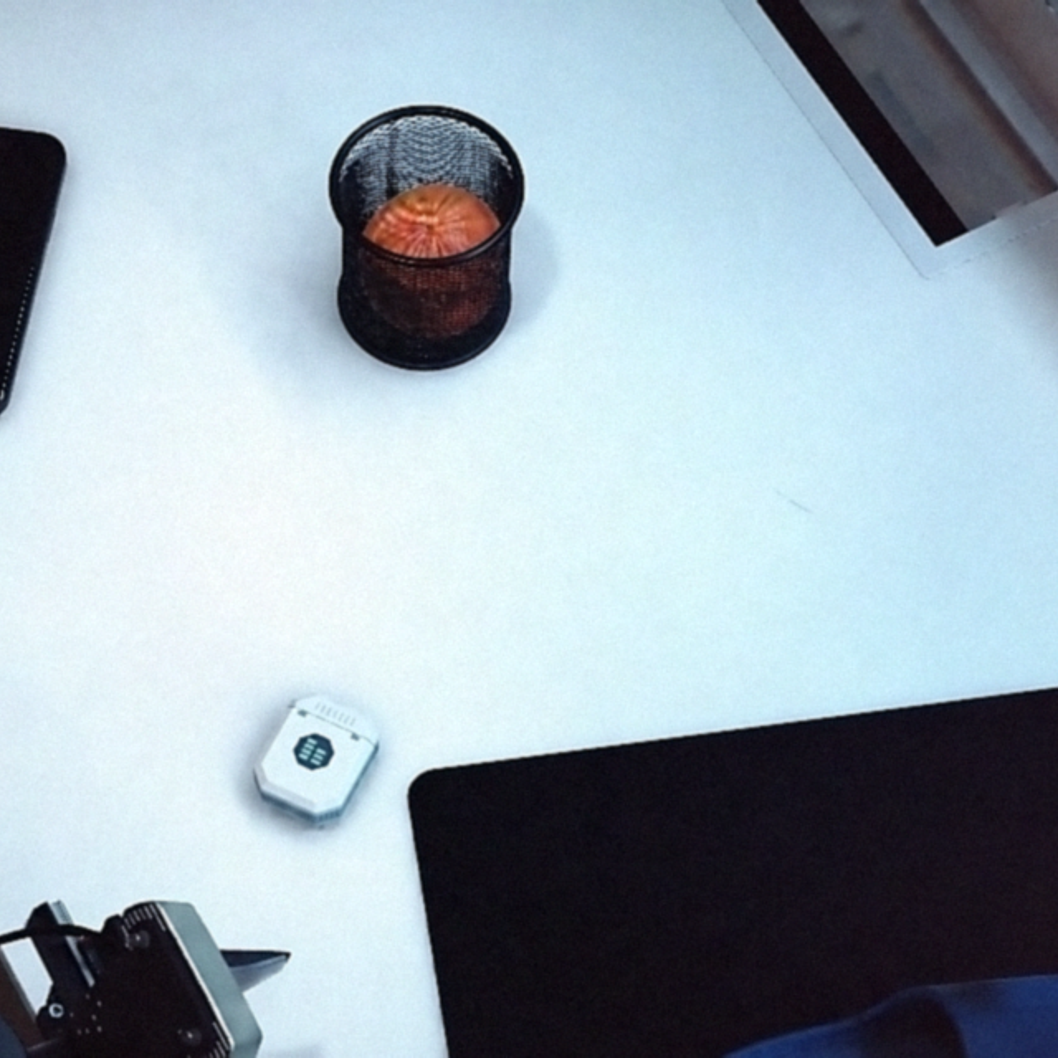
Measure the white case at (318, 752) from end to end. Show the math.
Real size ≈ 5.7 cm
Opposite edges: (285, 813), (346, 704)
Size in the image = sqrt((346 - 285)^2 + (813 - 704)^2) = 125 px
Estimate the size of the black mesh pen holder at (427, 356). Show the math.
Real size ≈ 13.0 cm
Opposite edges: (427, 105), (427, 371)
Size in the image = 371 - 105 = 266 px
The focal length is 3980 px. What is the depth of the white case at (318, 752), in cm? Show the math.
Depth = focal length * real size / size in the image = 3980 * 5.7 / 125 = 181.5 cm
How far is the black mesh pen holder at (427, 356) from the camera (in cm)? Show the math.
Depth = focal length * real size / size in the image = 3980 * 13.0 / 266 = 194.5 cm
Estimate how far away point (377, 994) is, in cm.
175.9
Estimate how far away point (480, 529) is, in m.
1.872
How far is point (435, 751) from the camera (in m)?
1.816
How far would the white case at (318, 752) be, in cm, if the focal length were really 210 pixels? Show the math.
Depth = focal length * real size / size in the image = 210 * 5.7 / 125 = 9.6 cm
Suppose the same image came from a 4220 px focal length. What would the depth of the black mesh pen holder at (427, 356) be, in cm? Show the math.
Depth = focal length * real size / size in the image = 4220 * 13.0 / 266 = 206.2 cm
